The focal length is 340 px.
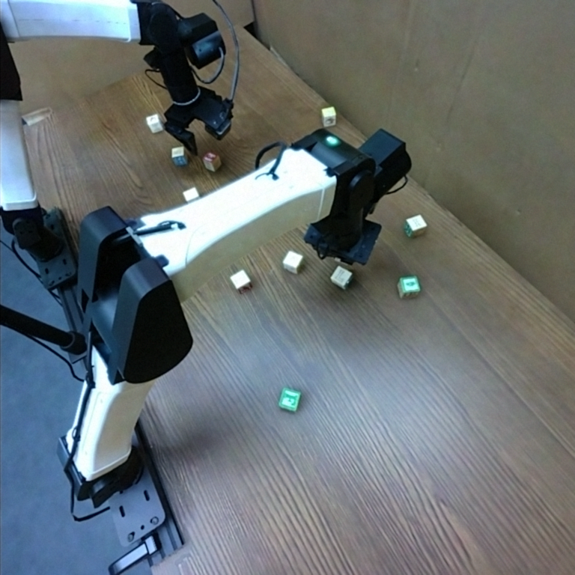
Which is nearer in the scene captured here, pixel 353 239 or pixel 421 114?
pixel 353 239

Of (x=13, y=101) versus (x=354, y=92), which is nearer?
(x=13, y=101)

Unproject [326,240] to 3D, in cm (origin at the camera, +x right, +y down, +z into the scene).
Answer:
(5.7, -6.8, 48.8)

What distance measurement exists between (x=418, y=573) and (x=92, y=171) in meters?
1.090

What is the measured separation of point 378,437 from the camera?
0.552 meters

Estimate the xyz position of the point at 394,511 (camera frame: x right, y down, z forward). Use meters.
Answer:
(0.161, 0.338, 0.507)

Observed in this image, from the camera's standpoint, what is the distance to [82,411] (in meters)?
0.341

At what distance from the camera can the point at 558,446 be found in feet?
1.705

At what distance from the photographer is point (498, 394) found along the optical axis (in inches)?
22.05

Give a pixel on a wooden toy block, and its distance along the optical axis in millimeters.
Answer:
[409,287], 626 millimeters

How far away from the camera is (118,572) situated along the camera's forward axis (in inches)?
19.09

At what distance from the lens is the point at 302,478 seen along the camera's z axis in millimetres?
540

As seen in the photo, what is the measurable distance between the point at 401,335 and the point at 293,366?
20.8 cm

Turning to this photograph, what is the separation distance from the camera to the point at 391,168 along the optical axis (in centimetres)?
40.7

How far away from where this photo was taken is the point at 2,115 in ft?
1.653

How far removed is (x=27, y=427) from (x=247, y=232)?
160.3 cm

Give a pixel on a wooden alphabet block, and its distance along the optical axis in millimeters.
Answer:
(416,227), 678 millimeters

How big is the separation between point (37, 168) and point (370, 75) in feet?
2.952
